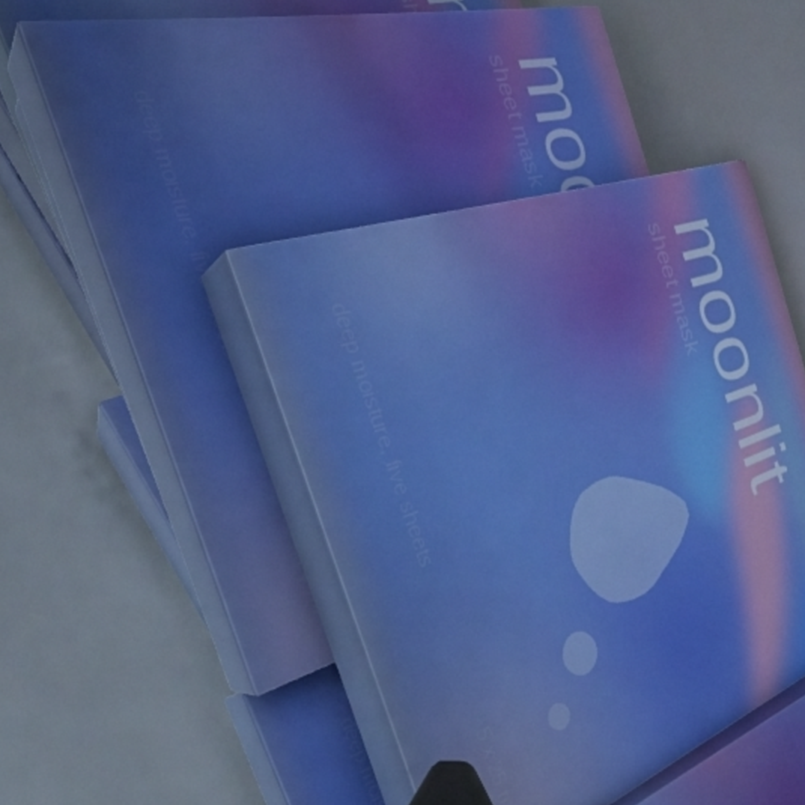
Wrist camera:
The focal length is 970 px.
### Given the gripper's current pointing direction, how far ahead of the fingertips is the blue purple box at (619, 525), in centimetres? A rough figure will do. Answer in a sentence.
Along where the gripper points, the separation between its tips and the blue purple box at (619, 525) is 12 cm.

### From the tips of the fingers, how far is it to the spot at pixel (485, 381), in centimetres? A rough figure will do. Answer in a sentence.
The spot at pixel (485, 381) is located 12 cm from the end effector's fingertips.

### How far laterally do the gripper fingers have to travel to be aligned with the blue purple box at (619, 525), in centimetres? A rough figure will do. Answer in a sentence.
To be in line with the blue purple box at (619, 525), the fingertips should slide 4 cm right.

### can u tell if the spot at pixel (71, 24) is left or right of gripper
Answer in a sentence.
In this image, the spot at pixel (71, 24) sits on the gripper's left.

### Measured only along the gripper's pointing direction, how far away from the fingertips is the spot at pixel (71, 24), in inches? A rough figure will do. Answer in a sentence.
For the fingertips to be even with the spot at pixel (71, 24), the arm must advance 5 in.

